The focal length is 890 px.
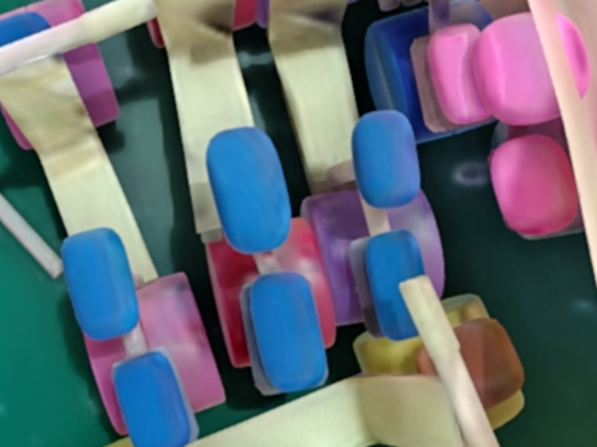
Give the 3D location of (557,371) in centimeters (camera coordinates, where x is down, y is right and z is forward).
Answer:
(3.9, 6.7, 24.3)

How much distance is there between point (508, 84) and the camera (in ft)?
0.61

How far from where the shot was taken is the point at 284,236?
169 millimetres

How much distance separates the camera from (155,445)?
0.18m

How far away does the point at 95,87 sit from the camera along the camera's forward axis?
0.659ft

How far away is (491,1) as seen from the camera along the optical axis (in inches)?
8.83

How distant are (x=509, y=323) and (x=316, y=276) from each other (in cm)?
6.6

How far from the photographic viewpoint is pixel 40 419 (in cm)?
22.2

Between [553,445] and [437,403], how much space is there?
7.8cm

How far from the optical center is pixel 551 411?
242mm

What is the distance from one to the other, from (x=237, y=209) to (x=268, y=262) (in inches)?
1.13

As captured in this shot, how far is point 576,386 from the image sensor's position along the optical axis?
9.57 inches

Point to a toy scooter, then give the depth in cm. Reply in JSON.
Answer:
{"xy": [135, 369], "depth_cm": 18.2}

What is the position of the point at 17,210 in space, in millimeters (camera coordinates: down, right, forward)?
(-3, -73, 225)
